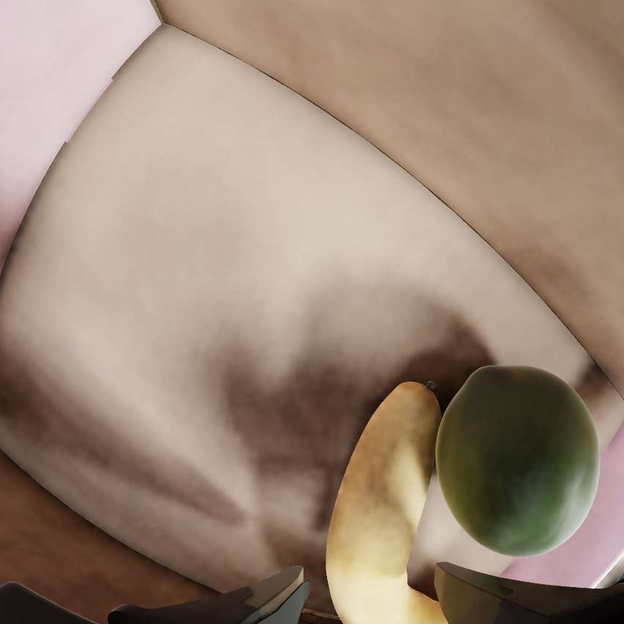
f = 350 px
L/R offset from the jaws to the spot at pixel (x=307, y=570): left by 3 centimetres
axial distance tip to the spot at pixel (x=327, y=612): 4 centimetres
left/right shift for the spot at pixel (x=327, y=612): left by 2 centimetres
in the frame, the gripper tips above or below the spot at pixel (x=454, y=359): below
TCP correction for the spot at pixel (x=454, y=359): right by 3 centimetres; up by 8 centimetres
